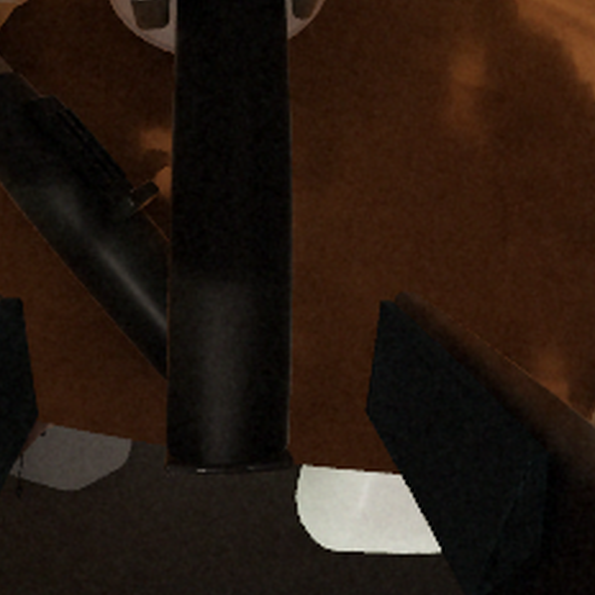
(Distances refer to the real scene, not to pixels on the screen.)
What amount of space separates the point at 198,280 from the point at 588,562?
0.246ft

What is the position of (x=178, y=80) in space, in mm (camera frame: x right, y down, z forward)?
(-22, -43, 89)

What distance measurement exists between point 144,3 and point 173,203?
0.131ft

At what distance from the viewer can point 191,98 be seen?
3.45 inches

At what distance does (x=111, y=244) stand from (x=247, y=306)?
0.059 m

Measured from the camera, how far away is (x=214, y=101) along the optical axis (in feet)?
0.286

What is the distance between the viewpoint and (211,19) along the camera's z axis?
0.086m

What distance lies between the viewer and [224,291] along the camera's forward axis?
9.0 cm

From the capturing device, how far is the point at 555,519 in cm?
3.9

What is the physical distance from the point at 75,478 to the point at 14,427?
1.096 m

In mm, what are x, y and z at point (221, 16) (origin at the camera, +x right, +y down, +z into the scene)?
(-12, -55, 86)

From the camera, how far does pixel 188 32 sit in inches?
3.42

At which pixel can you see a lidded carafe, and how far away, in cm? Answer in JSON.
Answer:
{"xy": [226, 29], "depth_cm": 8.6}

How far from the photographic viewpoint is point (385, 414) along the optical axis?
0.076 m

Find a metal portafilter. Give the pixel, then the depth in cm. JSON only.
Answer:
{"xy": [60, 175], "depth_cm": 12.4}

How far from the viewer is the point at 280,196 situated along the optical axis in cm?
9.3
